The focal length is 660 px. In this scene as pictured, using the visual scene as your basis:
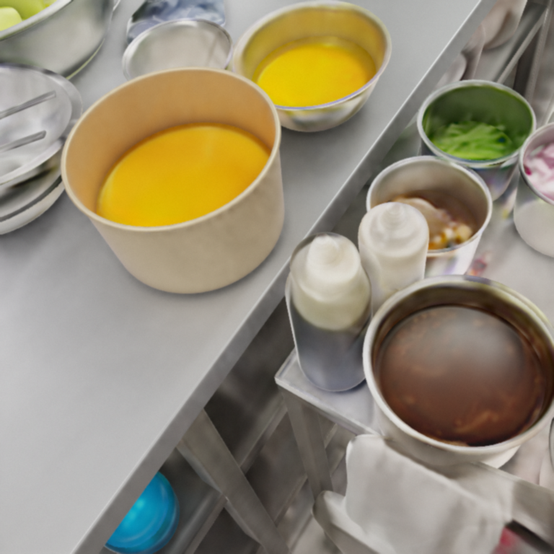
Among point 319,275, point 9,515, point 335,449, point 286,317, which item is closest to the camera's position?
point 319,275

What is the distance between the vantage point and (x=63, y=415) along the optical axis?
1.940 feet

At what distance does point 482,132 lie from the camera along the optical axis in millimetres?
758

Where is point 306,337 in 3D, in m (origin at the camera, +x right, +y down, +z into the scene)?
(0.026, 0.053, 0.569)

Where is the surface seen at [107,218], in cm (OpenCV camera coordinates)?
(-16.4, -5.7, 63.9)

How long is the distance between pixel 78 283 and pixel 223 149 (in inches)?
7.85

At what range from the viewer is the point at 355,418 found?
636mm

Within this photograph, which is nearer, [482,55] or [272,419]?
[272,419]

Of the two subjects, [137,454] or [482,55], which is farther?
[482,55]

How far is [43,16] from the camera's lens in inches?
28.01

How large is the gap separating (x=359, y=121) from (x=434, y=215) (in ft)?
0.450

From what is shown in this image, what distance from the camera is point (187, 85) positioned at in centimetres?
65.7

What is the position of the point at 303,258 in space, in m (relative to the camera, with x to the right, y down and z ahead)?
(0.021, -0.014, 0.517)

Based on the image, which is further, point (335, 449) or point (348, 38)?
point (335, 449)

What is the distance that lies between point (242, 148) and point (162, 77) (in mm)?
103

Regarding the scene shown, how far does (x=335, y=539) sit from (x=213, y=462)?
44.6cm

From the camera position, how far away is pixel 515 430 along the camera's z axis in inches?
20.95

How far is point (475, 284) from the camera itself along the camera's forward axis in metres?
0.576

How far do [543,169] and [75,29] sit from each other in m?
0.550

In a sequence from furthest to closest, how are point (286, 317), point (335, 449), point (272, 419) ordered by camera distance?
point (335, 449) → point (286, 317) → point (272, 419)

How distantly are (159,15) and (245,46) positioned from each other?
189mm

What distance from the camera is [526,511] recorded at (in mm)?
504

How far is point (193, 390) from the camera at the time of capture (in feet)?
1.927
